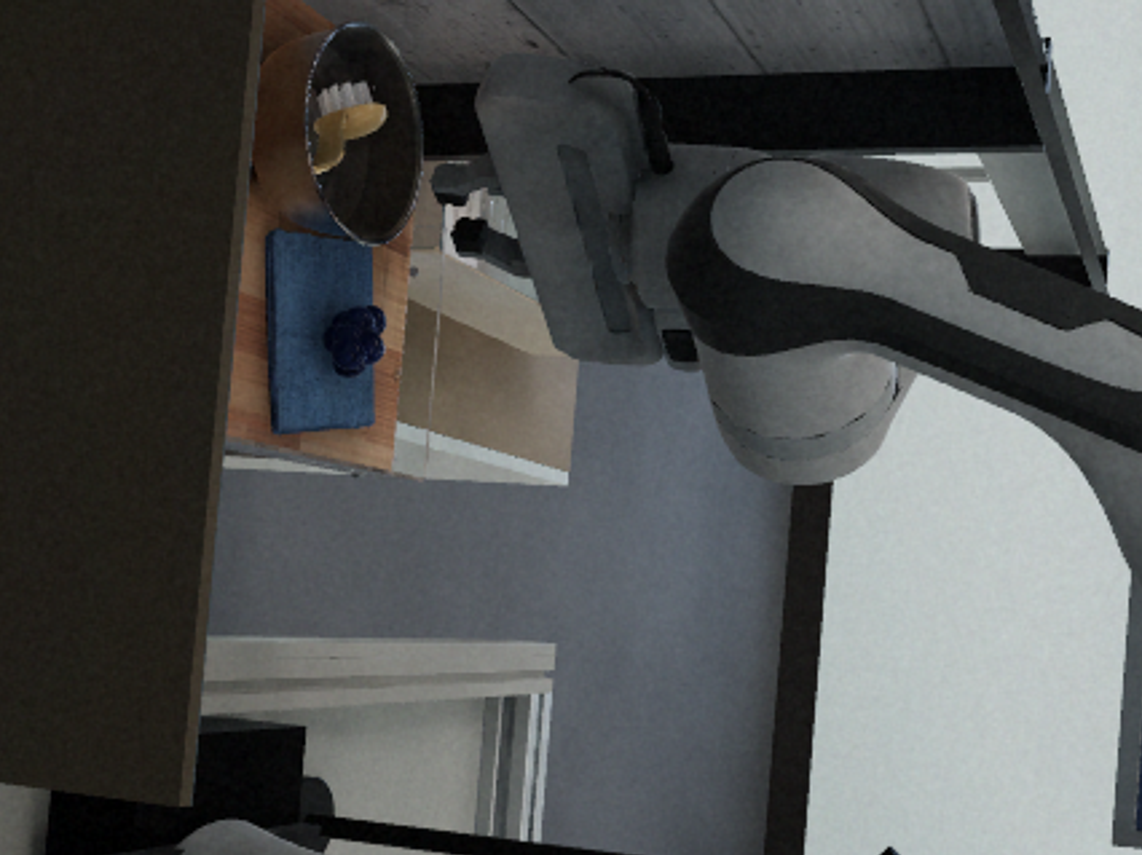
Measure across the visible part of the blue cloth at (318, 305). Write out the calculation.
True size ≈ 10.8 cm
Endpoints: (317, 236), (322, 431)
Size in pixels = √((322 - 317)² + (431 - 236)²) = 195 px
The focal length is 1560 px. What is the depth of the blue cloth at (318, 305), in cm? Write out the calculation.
Distance from the camera = focal length · true size / size in pixels = 1560 · 10.8 / 195 = 86.4 cm
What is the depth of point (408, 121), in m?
0.881
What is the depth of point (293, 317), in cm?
84.7
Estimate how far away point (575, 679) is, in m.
2.569
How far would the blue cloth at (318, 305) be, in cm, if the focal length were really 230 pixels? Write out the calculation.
Distance from the camera = focal length · true size / size in pixels = 230 · 10.8 / 195 = 12.7 cm
